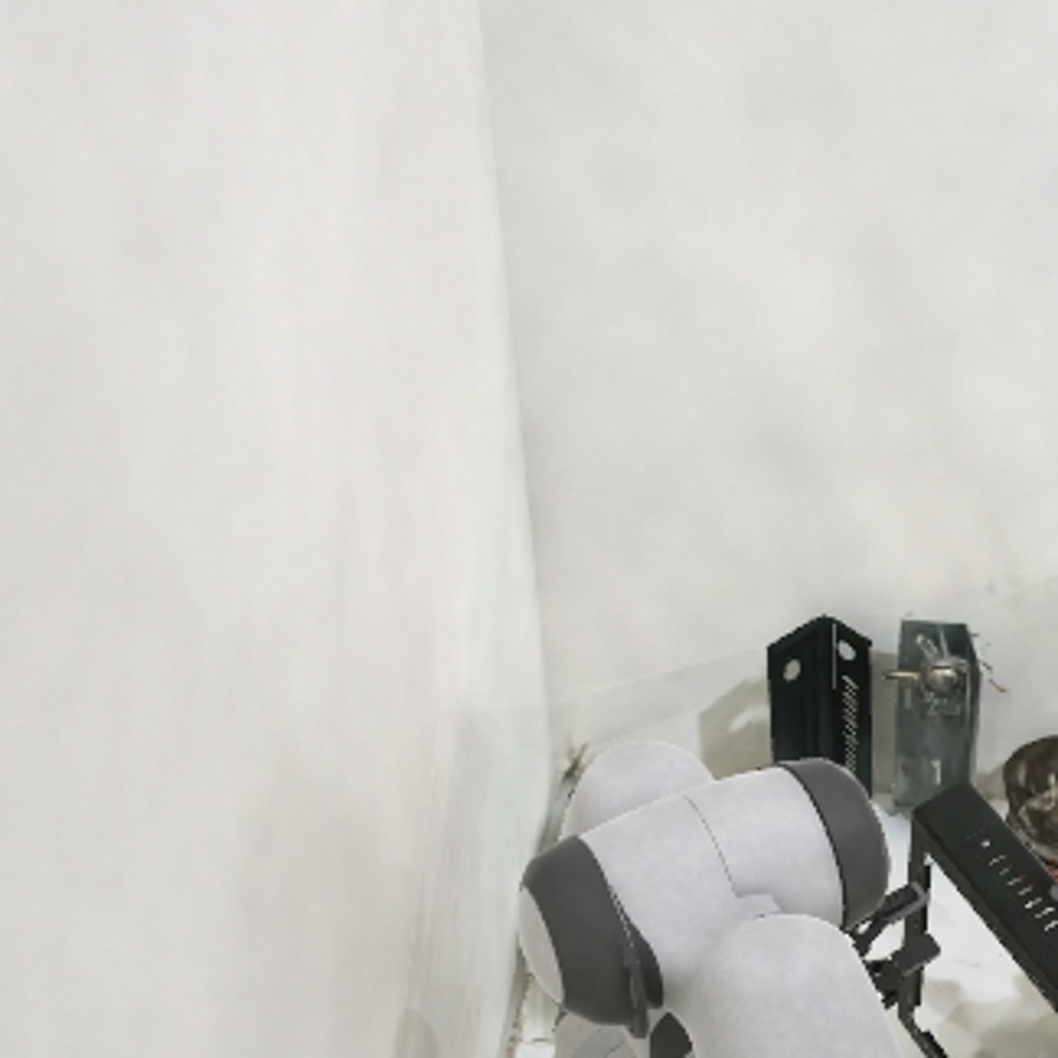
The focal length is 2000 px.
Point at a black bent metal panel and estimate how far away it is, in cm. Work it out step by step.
Pixel: (798, 713)
Edge pixels: (770, 706), (871, 706)
Apparent size = 871 − 770 = 101 px
Real size ≈ 10.3 cm
Distance = focal length × real size ÷ apparent size = 2000 × 10.3 ÷ 101 = 204.0 cm
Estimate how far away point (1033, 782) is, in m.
2.060
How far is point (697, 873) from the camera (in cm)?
109.8
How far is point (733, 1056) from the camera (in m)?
1.031
